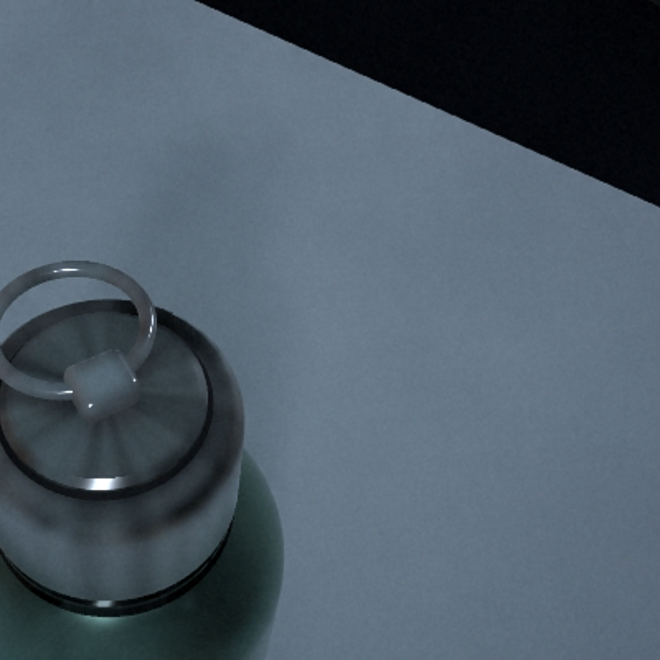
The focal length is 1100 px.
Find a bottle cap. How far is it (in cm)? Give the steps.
Position in the image: (144, 480)
Endpoints: (83, 598), (124, 274)
Span in the image = √((124 - 83)² + (598 - 274)²) = 327 px
True span ≈ 5.2 cm
Depth = focal length · true span / span in the image = 1100 · 5.2 / 327 = 17.5 cm
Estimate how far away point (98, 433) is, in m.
0.16
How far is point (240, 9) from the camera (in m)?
0.83
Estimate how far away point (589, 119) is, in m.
0.77
